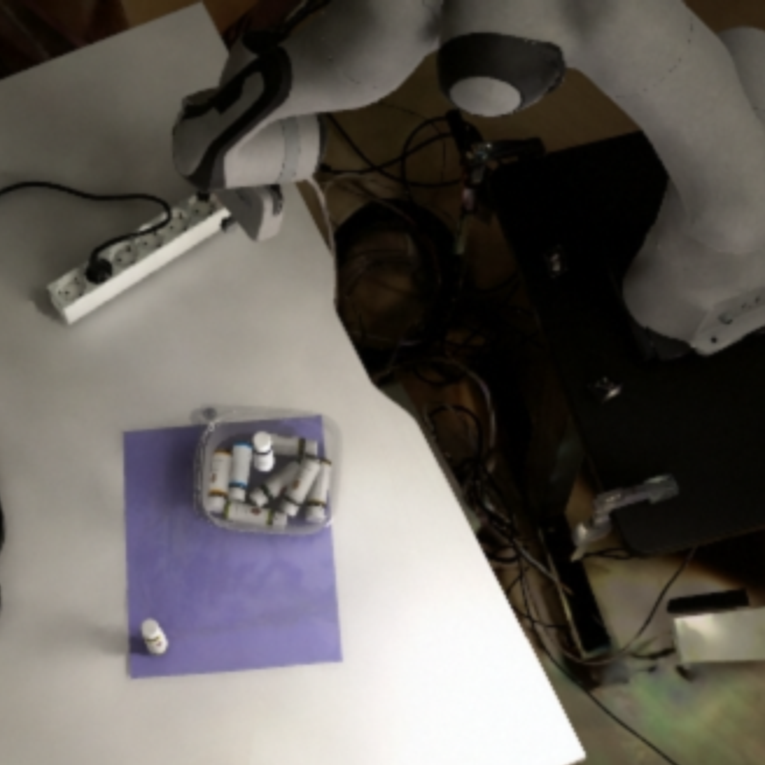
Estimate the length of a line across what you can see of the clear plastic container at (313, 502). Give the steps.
True size ≈ 18.6 cm
Edge pixels: (189, 466), (340, 473)
Size in the image = √((340 − 189)² + (473 − 466)²) = 151 px
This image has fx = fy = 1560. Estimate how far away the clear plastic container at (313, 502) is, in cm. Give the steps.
Depth = focal length × true size ÷ size in the image = 1560 × 18.6 ÷ 151 = 192.2 cm
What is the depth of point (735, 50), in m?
1.638
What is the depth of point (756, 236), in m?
1.596
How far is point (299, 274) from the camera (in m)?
2.083
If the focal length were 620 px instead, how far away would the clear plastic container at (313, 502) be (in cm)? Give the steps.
Depth = focal length × true size ÷ size in the image = 620 × 18.6 ÷ 151 = 76.4 cm
